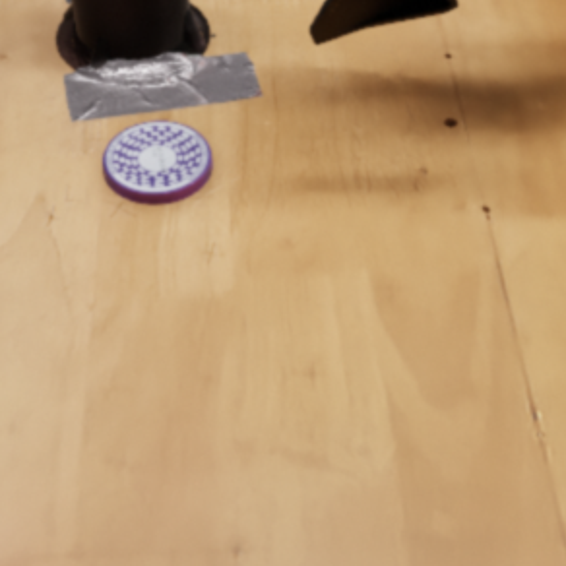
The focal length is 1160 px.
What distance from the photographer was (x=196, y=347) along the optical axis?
0.617 meters

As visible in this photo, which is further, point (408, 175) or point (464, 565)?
point (408, 175)

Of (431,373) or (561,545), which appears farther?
(431,373)

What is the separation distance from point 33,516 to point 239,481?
0.096 metres

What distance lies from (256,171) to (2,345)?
18.7 centimetres

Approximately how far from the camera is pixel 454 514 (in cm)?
55.8

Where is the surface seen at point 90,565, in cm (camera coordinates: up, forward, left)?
(-12.5, 53.7, 8.6)

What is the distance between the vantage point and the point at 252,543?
546mm

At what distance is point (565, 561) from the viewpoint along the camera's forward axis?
54.4cm

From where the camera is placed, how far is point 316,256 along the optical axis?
66.0 cm

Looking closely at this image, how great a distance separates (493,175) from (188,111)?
19.8cm

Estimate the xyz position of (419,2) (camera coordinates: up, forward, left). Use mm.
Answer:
(152, 617, -74)

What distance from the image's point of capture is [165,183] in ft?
2.245

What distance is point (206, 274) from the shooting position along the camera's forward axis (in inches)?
25.58

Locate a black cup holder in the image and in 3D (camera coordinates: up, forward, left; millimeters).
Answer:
(144, 66), at (142, 755, 92)

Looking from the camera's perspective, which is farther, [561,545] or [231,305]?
[231,305]

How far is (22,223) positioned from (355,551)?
0.272m

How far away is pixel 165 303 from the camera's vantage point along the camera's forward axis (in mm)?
636
